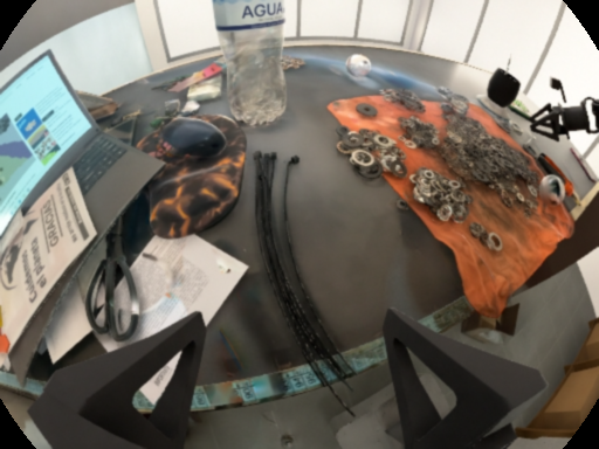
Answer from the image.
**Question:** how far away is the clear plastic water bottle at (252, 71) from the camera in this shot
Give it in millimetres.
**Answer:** Roughly 237 millimetres.

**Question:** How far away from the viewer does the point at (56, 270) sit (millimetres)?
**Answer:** Roughly 151 millimetres.

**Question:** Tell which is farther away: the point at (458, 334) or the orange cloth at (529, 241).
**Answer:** The point at (458, 334).

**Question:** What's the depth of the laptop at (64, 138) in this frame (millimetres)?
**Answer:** Roughly 228 millimetres.

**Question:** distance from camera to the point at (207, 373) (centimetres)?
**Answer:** Roughly 15.4 centimetres.

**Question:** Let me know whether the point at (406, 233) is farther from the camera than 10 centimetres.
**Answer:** Yep.

